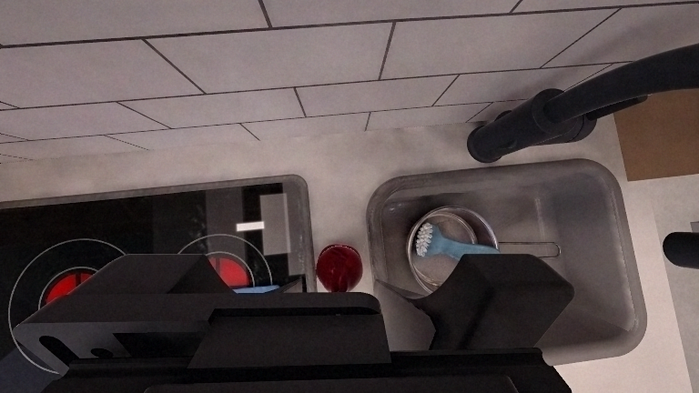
Question: Please tell me the depth of the light blue utensil at 425,238 as seen from the camera.
Options: 10.2 cm | 4.7 cm | 22.2 cm | 2.2 cm
Answer: 22.2 cm

Question: Depth to pixel 12,158, please.
Options: 36.4 cm | 17.5 cm | 158.2 cm | 75.9 cm
Answer: 17.5 cm

Question: Which is closer: pixel 115,156, pixel 411,305?
Options: pixel 411,305 | pixel 115,156
Answer: pixel 411,305

Question: distance from camera to pixel 643,290?
Options: 19.2 cm | 10.1 cm
Answer: 19.2 cm

Question: How far does pixel 604,107 lie from the point of view of this shot?
Options: 49.5 cm | 26.1 cm | 13.7 cm
Answer: 13.7 cm

Question: what depth is pixel 148,75 at
Options: 4.5 cm | 21.2 cm | 9.8 cm
Answer: 9.8 cm

